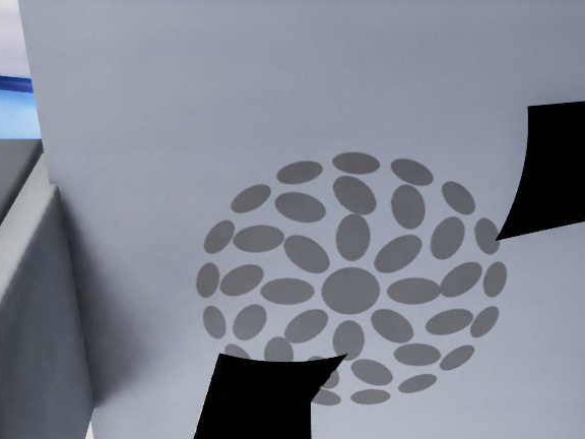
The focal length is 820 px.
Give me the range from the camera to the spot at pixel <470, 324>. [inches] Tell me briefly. The depth is 3.1 in.
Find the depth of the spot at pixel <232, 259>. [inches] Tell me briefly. Approximately 3.0 in.
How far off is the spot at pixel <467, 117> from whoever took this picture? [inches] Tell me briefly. About 2.7 in.
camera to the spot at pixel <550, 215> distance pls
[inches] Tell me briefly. Looks like 0.7 in.
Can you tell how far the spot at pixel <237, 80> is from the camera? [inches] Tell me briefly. The depth is 2.6 in.
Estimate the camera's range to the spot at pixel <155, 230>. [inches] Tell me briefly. It's about 2.9 in away.
